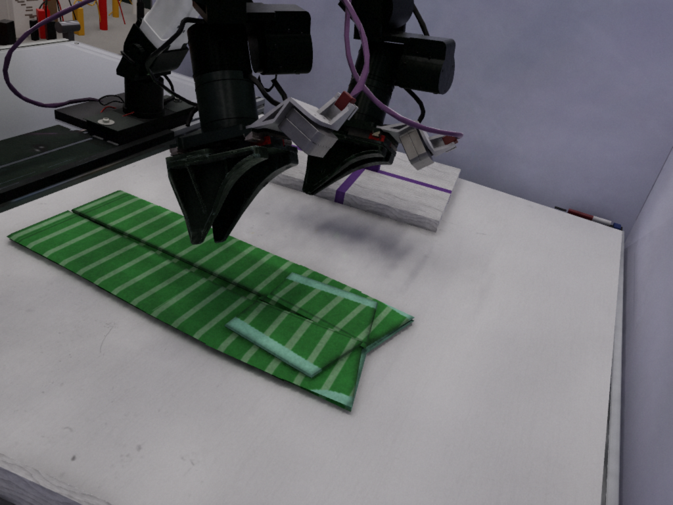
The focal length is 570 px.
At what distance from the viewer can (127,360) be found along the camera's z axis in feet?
1.678

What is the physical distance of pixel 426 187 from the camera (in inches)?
36.02

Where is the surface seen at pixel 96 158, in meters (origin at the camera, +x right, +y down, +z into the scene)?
(-0.359, -0.141, 0.846)

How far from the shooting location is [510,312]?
26.85 inches

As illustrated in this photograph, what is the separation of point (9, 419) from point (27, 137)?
56.3 centimetres

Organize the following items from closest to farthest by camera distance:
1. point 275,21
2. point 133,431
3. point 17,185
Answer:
1. point 133,431
2. point 275,21
3. point 17,185

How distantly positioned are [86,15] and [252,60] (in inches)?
67.11

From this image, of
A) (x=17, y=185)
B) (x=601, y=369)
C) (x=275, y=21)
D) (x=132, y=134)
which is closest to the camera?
(x=275, y=21)

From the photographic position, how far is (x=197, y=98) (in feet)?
1.790

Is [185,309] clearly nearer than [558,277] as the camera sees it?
Yes

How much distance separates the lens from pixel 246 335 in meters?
0.546

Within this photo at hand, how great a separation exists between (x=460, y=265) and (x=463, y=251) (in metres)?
0.043

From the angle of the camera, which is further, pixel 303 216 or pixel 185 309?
pixel 303 216

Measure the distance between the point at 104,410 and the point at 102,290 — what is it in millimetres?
167

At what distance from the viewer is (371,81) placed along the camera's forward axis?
2.326 feet

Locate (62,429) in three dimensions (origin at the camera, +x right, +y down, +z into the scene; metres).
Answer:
(-0.213, 0.137, 0.439)

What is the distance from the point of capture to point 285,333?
1.832 ft

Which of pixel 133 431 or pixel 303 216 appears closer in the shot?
pixel 133 431

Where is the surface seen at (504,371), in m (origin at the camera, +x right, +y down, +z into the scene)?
(0.174, 0.123, 0.587)

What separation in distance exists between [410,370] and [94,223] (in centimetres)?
41.1

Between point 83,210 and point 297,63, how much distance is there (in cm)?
33.5

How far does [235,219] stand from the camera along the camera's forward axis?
58.7 cm

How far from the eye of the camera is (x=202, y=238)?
553 mm
